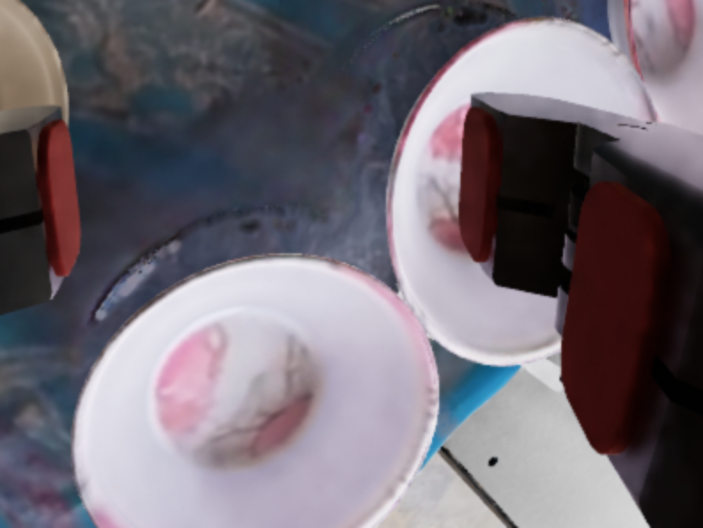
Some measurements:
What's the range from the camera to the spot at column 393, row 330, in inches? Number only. 11.1
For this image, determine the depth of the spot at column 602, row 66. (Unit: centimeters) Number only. 28.6
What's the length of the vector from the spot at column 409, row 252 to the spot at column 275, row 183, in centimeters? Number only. 6.6
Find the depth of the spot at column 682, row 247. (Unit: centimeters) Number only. 6.6
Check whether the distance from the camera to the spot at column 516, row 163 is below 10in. yes
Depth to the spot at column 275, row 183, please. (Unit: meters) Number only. 0.282
